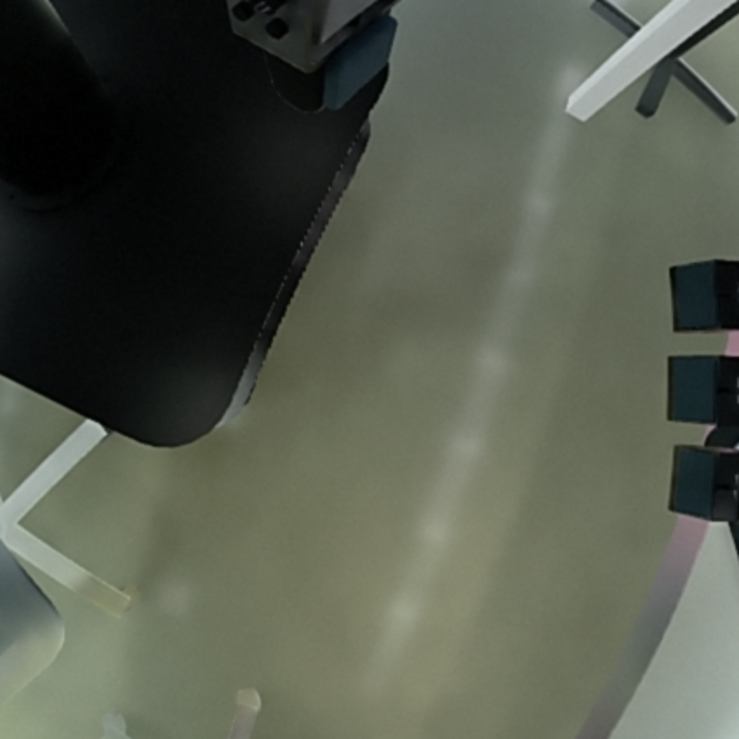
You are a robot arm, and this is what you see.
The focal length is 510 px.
The z-distance from the camera to pixel (218,305) is 519 mm.
The depth of pixel (258,268) is 524 mm.
From where the picture was taken, pixel (98,395) is about 500 mm away.
Pixel (299,127) sits 532 mm from the camera.
The camera depth at pixel (369,86) is 543 mm.
